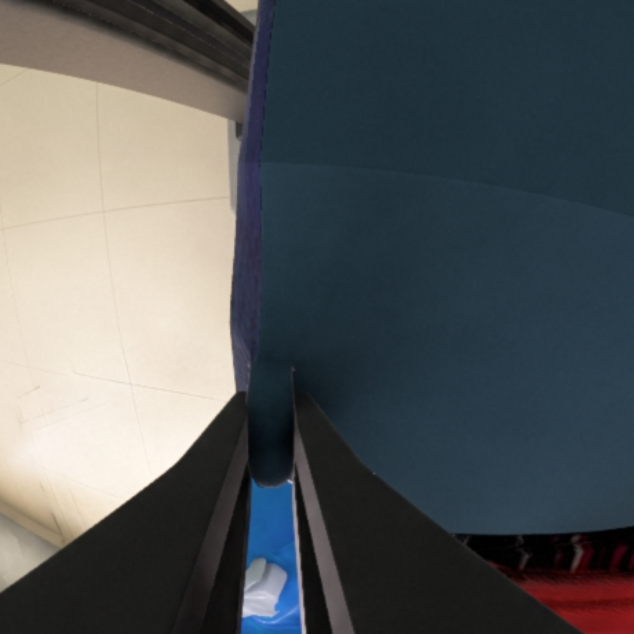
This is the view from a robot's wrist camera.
- Which is further into the scene, point x=604, y=404 or point x=433, y=478? Answer in a sentence.
- That's point x=433, y=478.
- Give me the difference in range between point x=18, y=225 and point x=261, y=297, the first being farther. Answer in a sentence.
- That's about 114.3 cm.
- how far point x=261, y=297 from point x=93, y=8
Tell me briefly.
- Estimated: 26.5 cm.
